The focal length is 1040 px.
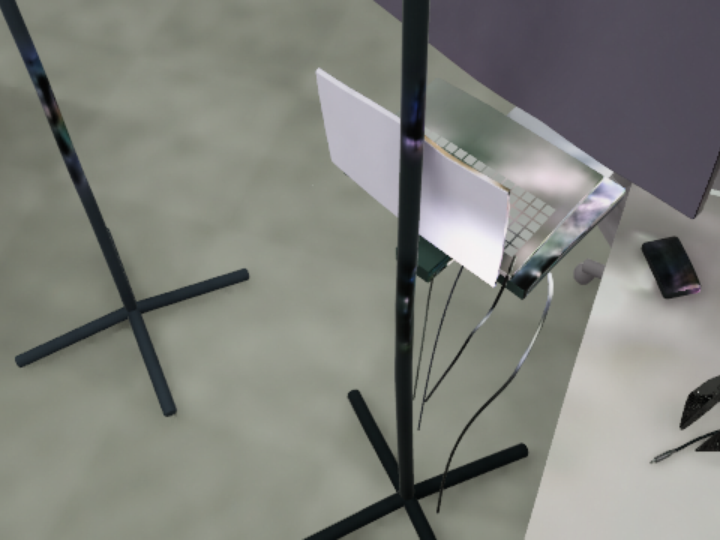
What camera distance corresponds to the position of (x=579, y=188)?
4.925ft

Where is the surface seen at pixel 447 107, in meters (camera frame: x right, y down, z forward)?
(0.136, -0.252, 1.607)

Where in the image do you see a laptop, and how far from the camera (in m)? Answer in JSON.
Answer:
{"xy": [474, 150], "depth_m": 1.552}

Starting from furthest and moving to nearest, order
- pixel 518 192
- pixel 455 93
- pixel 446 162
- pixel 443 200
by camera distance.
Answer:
pixel 455 93 > pixel 518 192 > pixel 443 200 > pixel 446 162

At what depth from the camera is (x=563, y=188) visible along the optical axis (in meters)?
1.502

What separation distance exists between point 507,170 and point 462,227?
0.669 ft

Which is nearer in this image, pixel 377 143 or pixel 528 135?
pixel 377 143

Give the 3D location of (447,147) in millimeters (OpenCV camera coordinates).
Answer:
(132, -183, 1557)

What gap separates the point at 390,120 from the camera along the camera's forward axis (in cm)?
129.9

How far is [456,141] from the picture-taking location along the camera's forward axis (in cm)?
156.4

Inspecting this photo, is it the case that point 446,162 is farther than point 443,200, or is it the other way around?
point 443,200

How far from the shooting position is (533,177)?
1.516m

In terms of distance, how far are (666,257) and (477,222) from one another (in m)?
0.432

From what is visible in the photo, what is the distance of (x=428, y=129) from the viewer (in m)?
1.581

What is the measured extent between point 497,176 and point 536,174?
57 mm

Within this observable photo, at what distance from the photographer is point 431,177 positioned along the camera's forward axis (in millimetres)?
1328

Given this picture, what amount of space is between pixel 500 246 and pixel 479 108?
35.1 cm

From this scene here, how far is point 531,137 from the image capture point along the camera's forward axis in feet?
5.128
